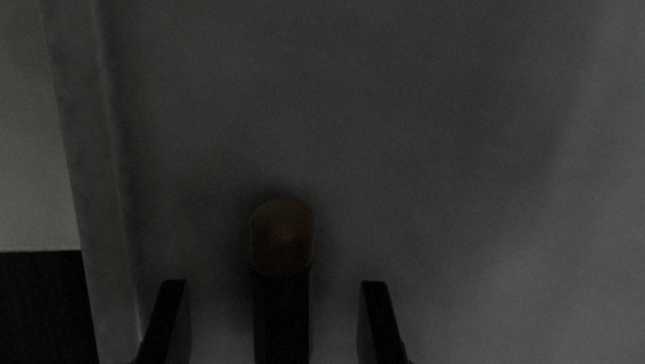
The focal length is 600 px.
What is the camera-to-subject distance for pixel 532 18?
13.4 cm

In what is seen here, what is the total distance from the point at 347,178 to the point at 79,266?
52.85 inches

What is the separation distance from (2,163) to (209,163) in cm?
23.5

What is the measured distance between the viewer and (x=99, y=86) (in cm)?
13.1

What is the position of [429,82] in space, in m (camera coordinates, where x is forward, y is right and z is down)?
(0.139, 0.025, -0.023)

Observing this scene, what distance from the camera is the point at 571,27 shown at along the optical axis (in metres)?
0.136

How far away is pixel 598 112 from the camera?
14.6 cm

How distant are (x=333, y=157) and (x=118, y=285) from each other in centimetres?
6.6

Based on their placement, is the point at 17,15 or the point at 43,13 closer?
the point at 43,13

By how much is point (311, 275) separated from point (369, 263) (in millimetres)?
20

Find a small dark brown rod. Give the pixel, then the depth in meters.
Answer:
(284, 331), 0.147 meters

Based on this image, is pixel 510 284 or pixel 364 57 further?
pixel 510 284

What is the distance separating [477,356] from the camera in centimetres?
17.8

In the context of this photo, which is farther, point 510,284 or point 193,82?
point 510,284

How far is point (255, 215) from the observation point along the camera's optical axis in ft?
0.458

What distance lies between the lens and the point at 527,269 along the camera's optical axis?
0.165 m

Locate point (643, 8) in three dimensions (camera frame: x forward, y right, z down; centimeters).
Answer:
(13.5, 7.0, -3.8)

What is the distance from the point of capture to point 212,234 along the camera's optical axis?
0.155 meters
